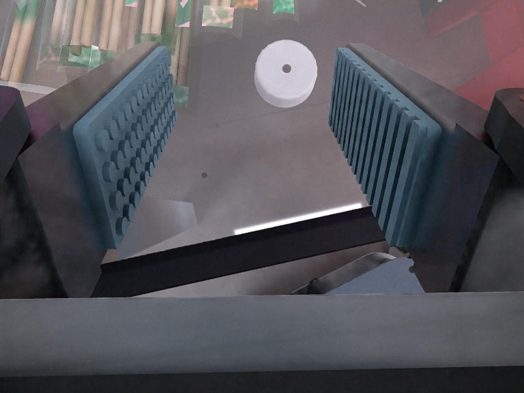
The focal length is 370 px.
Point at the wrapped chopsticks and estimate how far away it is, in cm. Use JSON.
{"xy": [182, 46], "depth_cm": 17.9}
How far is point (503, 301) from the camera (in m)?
0.023
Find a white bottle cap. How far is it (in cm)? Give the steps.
Location: (283, 52)
Endpoints: (285, 39), (285, 107)
Apparent span = 107 - 39 = 68 px
Real span ~ 3.1 cm
Depth = focal length * real span / apparent span = 370 * 3.1 / 68 = 16.9 cm
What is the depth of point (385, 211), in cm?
6.6
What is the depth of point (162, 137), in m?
0.093
